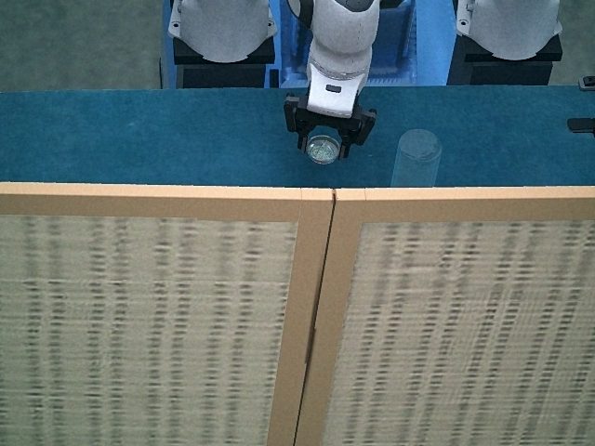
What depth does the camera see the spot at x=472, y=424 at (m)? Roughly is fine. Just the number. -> 2.2
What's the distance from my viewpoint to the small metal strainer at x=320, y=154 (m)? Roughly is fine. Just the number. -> 2.9
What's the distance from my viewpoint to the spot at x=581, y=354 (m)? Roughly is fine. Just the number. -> 2.1
